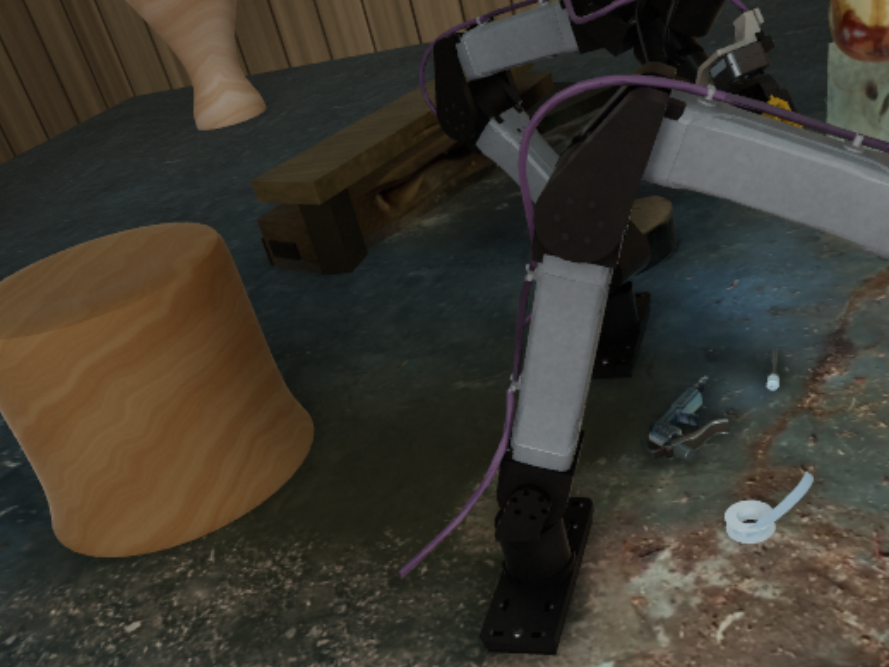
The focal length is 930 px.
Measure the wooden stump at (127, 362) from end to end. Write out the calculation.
Physical size ≈ 40.1 cm
Edge pixels: (70, 247), (210, 531)
Apparent size = √((210 - 70)² + (531 - 247)²) = 317 px
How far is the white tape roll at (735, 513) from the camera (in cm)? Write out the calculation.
Physical size ≈ 7.7 cm
Edge pixels: (726, 532), (799, 499)
Apparent size = √((799 - 726)² + (532 - 499)²) = 80 px
Distance from the camera = focal length · physical size / apparent size = 930 · 7.7 / 80 = 89.5 cm
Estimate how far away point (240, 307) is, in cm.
110.6
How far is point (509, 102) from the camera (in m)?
1.19
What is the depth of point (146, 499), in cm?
106.5
